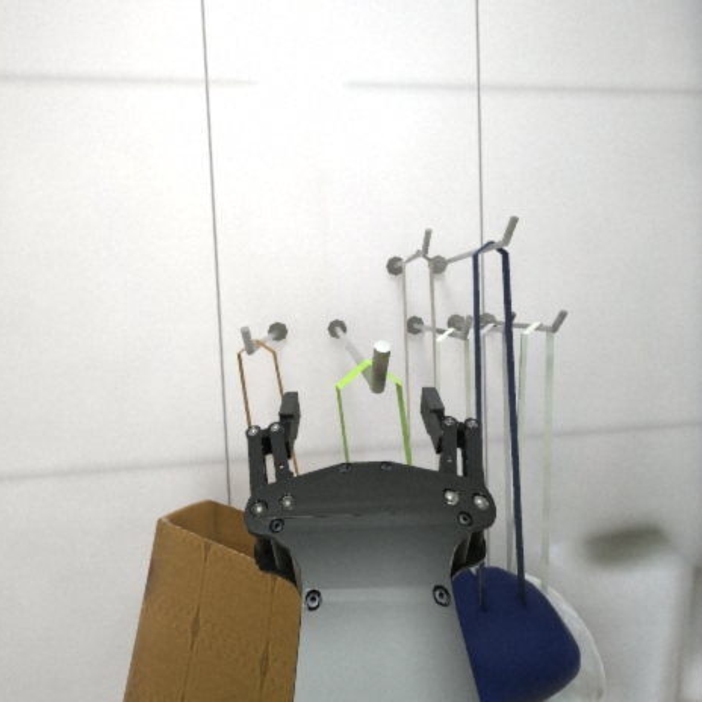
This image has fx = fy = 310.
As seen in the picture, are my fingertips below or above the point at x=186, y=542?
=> Above
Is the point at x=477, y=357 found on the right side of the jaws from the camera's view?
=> Yep
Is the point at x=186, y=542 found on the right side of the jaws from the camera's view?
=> Nope
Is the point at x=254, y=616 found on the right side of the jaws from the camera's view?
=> Nope
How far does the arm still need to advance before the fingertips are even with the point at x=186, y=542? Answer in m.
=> 0.067 meters
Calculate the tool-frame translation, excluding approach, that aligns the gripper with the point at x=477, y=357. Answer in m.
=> 0.146 meters right, 0.073 meters down
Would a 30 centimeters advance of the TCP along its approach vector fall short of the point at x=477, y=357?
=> Nope
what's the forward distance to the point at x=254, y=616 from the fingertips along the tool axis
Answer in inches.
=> 0.7 inches
